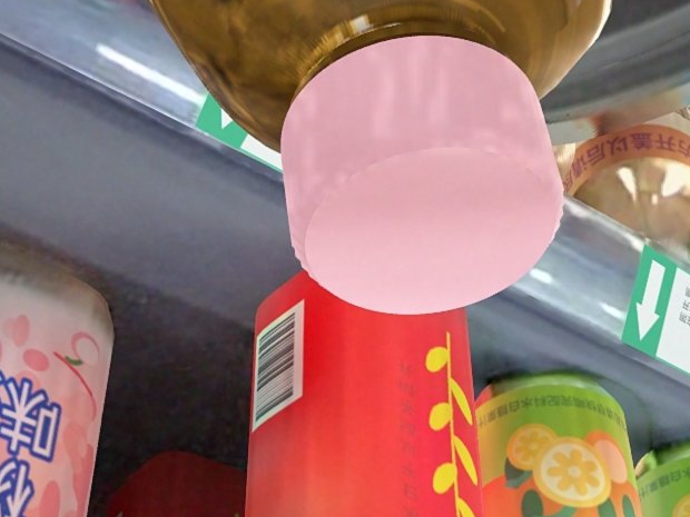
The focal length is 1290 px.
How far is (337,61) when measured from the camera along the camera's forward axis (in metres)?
0.18

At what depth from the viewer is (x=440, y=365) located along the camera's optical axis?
0.44 m

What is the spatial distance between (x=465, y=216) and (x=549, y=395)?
328mm

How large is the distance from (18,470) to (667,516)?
26.5 cm

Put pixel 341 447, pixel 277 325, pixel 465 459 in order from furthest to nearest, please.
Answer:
pixel 277 325, pixel 465 459, pixel 341 447

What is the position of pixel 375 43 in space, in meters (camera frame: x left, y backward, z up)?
(-0.004, -0.179, 0.030)

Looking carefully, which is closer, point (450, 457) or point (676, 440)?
point (450, 457)

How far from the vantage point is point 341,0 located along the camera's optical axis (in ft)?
0.62

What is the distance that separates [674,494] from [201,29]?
1.259ft

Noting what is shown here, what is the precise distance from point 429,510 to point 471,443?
0.04 meters

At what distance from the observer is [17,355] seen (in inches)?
16.77

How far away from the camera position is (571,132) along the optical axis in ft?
1.89

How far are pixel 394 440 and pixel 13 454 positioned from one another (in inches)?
4.66

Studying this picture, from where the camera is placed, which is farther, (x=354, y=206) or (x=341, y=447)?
(x=341, y=447)

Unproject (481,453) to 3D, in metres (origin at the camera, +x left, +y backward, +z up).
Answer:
(-0.052, -0.496, -0.075)

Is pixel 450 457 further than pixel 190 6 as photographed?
Yes

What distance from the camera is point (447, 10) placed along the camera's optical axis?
0.19 metres

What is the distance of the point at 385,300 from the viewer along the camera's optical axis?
0.627 ft

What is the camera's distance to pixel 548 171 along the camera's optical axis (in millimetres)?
175

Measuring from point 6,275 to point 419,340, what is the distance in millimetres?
143

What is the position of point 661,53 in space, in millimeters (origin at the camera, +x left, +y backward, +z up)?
(-138, -563, 89)

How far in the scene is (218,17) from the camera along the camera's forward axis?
0.20 m

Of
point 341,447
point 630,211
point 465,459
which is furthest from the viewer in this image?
point 630,211
